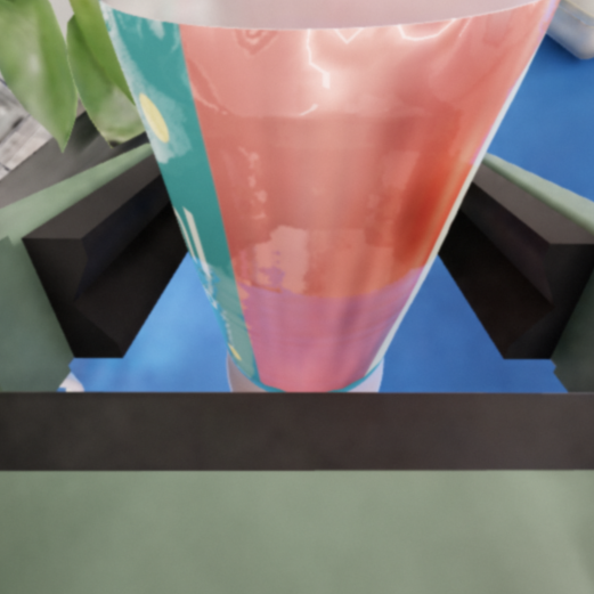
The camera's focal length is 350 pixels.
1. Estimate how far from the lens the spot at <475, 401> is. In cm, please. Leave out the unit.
2.4
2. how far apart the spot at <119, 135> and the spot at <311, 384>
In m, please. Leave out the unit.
0.219
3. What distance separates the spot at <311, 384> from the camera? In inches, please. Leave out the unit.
3.9
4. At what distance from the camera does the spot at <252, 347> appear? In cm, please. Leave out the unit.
8.8
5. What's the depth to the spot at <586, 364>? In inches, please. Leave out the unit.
1.9
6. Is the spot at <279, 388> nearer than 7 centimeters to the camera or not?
No.
